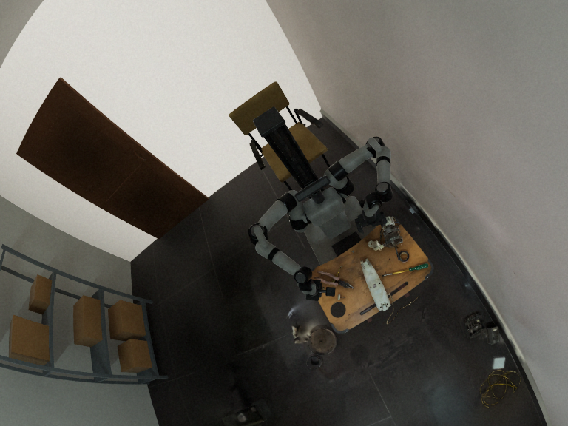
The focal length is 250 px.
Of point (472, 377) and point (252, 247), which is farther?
point (252, 247)

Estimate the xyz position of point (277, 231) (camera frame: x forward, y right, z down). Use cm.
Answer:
(215.9, -5.5, 16.0)

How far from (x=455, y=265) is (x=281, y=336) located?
138.6 cm

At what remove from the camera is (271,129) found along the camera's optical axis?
0.89m

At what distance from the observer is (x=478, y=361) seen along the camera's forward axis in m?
1.03

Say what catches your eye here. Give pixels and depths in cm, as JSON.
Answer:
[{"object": "grey motor", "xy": [393, 240], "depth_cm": 110.7}, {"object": "white plastic housing", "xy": [372, 275], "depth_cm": 111.6}, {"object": "round metal cover", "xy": [317, 341], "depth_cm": 154.1}, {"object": "yellow-brown chair", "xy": [264, 103], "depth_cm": 174.8}]

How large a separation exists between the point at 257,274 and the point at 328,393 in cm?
114.5

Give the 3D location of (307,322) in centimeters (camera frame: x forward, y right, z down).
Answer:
(169.0, 17.3, 80.8)

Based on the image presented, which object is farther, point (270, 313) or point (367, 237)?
point (270, 313)

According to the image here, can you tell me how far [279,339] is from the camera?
67.47 inches

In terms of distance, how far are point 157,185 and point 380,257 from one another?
2180 mm

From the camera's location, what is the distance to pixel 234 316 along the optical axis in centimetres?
196.0

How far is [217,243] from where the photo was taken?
7.877ft

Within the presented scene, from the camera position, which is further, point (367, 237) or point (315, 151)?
point (315, 151)

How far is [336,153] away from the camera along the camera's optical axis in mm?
2256

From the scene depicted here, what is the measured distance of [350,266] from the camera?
1236 millimetres

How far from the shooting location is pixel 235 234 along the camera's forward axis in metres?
2.35

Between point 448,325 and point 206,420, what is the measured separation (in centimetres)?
213.3
